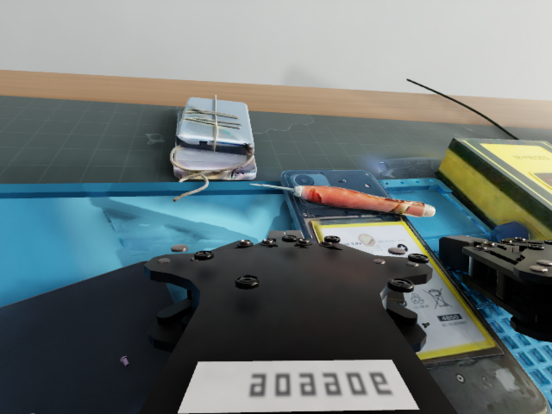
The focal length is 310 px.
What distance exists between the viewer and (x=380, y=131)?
35.1 centimetres

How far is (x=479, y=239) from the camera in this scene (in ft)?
0.584

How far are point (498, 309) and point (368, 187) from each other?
10.6 centimetres

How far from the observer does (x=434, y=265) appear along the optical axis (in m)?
0.172

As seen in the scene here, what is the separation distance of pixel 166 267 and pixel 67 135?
22.2 cm

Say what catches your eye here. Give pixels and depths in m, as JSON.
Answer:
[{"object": "pale blue phone", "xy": [220, 126], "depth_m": 0.259}, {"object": "orange screwdriver", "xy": [334, 196], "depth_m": 0.192}, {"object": "pale lavender phone", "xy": [219, 170], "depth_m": 0.221}]

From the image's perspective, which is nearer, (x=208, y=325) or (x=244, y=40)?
(x=208, y=325)

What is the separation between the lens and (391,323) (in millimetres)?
62

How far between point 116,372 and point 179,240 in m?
0.075

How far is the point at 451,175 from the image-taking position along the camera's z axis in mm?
267

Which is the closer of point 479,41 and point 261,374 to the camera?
point 261,374

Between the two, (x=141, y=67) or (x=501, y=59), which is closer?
(x=141, y=67)

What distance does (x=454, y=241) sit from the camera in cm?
17.7

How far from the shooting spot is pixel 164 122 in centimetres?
29.3

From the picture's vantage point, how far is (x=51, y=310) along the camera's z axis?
0.129m

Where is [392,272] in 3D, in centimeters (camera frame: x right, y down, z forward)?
(3.5, 2.0, 9.1)

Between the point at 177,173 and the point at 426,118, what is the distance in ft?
1.150

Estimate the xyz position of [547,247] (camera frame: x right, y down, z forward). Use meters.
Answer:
(0.128, 0.019, 0.142)
